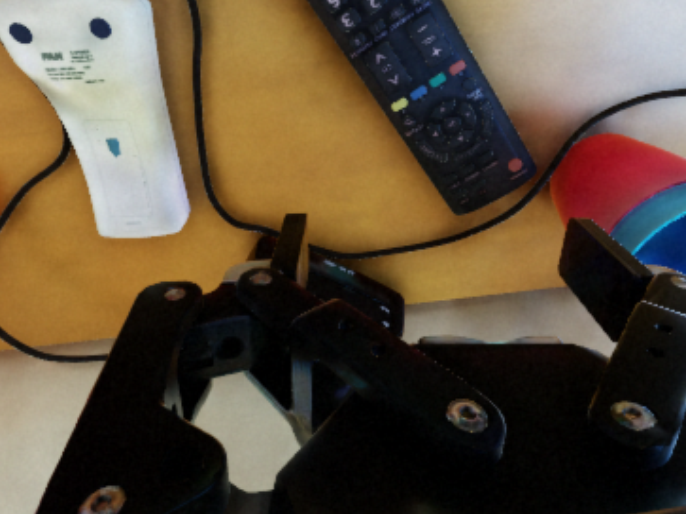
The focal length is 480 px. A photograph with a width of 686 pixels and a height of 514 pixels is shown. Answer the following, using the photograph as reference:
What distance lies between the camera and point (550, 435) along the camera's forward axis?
80 millimetres

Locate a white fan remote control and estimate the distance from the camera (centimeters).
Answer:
[78,23], 19.2 centimeters

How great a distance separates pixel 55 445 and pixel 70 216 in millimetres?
138

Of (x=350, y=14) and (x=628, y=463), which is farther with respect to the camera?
(x=350, y=14)

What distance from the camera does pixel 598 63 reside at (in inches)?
9.28

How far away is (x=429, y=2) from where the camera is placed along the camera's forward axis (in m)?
0.20

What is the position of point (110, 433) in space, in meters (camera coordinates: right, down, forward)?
(-0.034, 0.025, 0.077)

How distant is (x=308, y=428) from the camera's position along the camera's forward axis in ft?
0.34

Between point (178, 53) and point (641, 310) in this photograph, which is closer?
point (641, 310)

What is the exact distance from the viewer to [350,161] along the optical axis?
0.27 m

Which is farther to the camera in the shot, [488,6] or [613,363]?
[488,6]

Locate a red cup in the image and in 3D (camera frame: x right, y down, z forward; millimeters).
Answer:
[584, 188], at (118, -35, 224)

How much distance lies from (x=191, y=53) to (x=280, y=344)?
184mm

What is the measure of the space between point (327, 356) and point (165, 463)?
0.098 feet

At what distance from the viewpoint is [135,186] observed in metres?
0.25

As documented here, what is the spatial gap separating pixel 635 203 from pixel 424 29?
11.8 centimetres

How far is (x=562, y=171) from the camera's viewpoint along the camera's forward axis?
0.827 feet

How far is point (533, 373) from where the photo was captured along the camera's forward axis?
92 millimetres

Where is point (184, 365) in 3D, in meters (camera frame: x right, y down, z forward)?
(-0.036, 0.023, 0.114)
